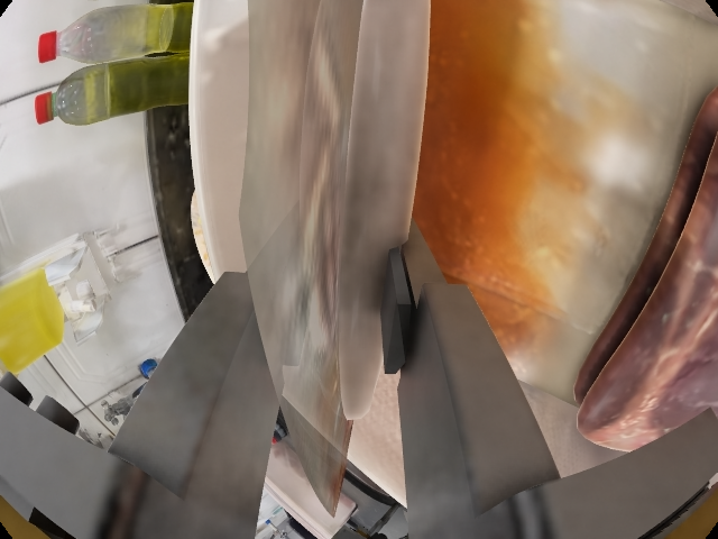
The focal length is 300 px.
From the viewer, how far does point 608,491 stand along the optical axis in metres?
0.010

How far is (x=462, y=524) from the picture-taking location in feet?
0.054

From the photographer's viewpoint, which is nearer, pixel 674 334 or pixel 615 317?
pixel 674 334

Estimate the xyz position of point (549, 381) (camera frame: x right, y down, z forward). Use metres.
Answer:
(0.132, 0.078, 0.172)

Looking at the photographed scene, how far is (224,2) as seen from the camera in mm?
102

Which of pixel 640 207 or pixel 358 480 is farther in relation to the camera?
pixel 358 480

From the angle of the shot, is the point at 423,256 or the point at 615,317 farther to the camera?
the point at 615,317

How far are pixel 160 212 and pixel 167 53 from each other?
8.35 inches

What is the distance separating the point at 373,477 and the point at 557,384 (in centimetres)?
13.7

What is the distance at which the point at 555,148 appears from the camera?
0.408ft

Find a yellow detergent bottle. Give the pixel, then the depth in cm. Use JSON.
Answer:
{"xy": [155, 82], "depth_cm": 21.1}

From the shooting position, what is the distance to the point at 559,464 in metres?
0.129

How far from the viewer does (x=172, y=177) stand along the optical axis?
33.8cm

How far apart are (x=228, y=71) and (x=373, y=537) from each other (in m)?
0.567

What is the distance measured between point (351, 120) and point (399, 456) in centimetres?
17.1

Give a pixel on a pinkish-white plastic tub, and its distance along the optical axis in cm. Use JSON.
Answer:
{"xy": [324, 533], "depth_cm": 51.8}

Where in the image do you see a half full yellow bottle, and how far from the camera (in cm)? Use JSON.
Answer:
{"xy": [123, 34], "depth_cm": 15.6}

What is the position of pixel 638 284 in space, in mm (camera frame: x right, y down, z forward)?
(142, 8, 107)

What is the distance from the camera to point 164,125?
0.294 metres

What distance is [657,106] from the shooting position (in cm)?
7.7
